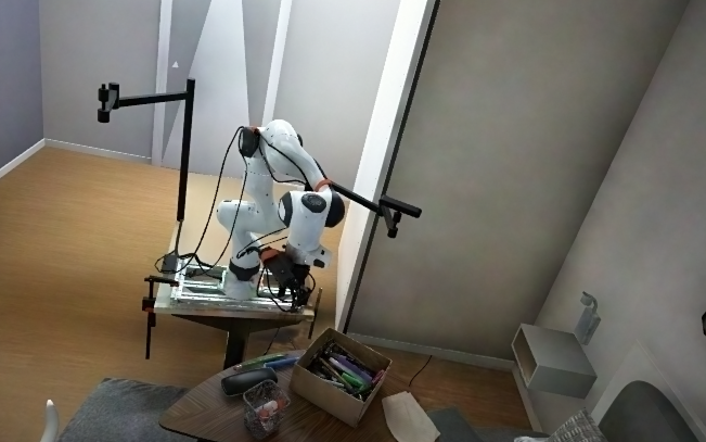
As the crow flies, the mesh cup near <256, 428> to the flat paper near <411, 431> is 0.45 meters.
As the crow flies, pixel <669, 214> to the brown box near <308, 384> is 1.68 meters.
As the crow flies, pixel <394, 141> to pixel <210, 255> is 1.05 meters.
